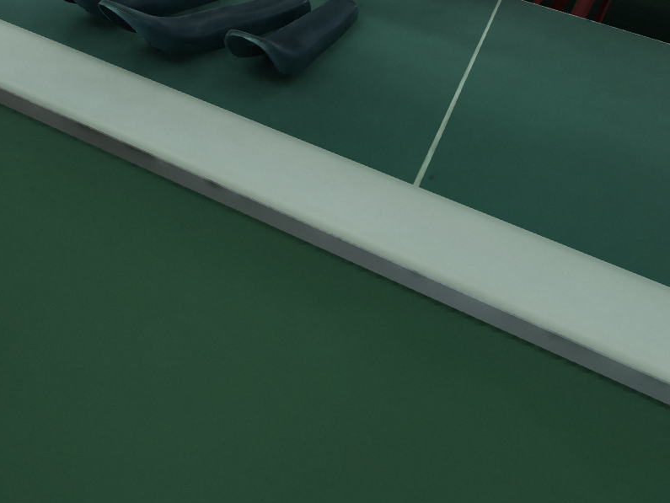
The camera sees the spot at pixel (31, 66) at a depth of 17.0 cm.
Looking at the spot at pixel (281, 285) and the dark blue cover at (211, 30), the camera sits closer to the spot at pixel (281, 285).
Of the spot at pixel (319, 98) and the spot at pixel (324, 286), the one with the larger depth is the spot at pixel (319, 98).
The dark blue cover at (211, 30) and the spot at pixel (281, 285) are 14.1 cm apart.
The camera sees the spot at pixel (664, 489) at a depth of 11.3 cm.
